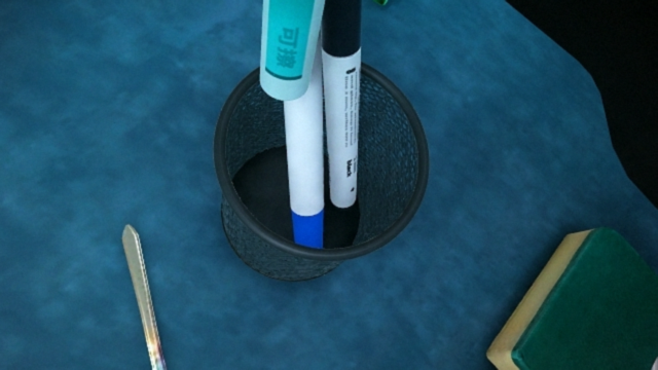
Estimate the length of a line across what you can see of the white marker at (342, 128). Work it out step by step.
Actual span ≈ 1.5 cm
Edges: (326, 128), (358, 128)
Apparent span = 358 - 326 = 32 px
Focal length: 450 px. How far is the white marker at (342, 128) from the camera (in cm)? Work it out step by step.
Distance from the camera = focal length · actual span / apparent span = 450 · 1.5 / 32 = 21.1 cm
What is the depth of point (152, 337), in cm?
22.7
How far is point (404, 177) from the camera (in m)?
0.203
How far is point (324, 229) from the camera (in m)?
0.264
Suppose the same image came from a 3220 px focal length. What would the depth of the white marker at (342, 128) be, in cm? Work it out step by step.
Distance from the camera = focal length · actual span / apparent span = 3220 · 1.5 / 32 = 150.9 cm
